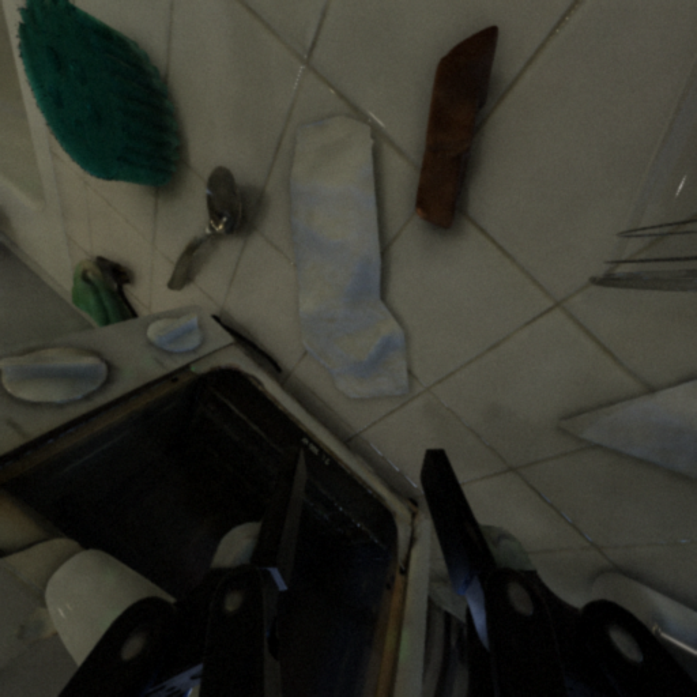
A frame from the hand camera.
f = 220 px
In this image, is the metal spoon at x=226, y=195 over 100 mm away from the camera?
Answer:
Yes
What distance is the green scrubber at x=98, y=128 from the camera at? In mm, please. Number only.
Answer:
173
Looking at this photo, is the green cloth at x=83, y=296 farther from the camera than the crumpled white paper at x=673, y=419?
Answer:
Yes
